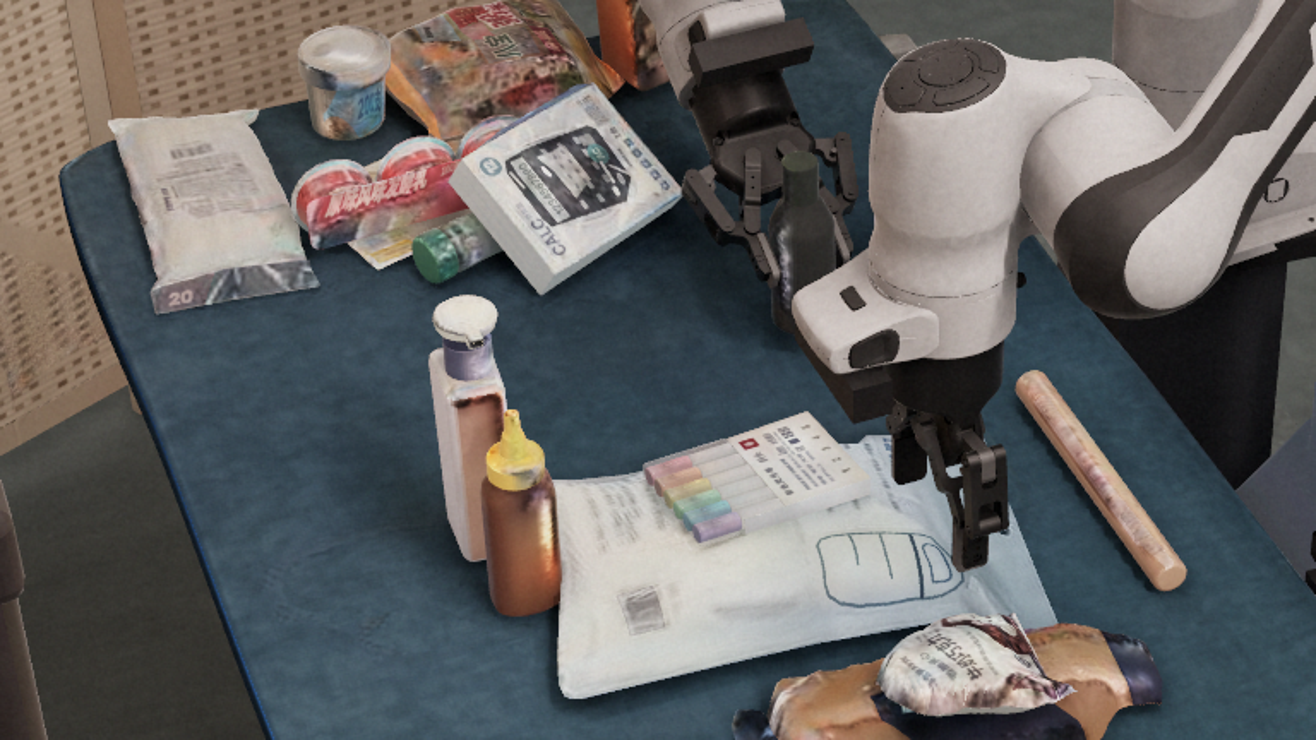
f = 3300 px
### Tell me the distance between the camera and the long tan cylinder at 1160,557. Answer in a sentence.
The estimated depth of the long tan cylinder at 1160,557 from the camera is 228cm.

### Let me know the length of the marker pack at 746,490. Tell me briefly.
The length of the marker pack at 746,490 is about 14cm.

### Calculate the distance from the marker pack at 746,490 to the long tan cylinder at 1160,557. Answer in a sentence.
The estimated distance from the long tan cylinder at 1160,557 to the marker pack at 746,490 is 29cm.

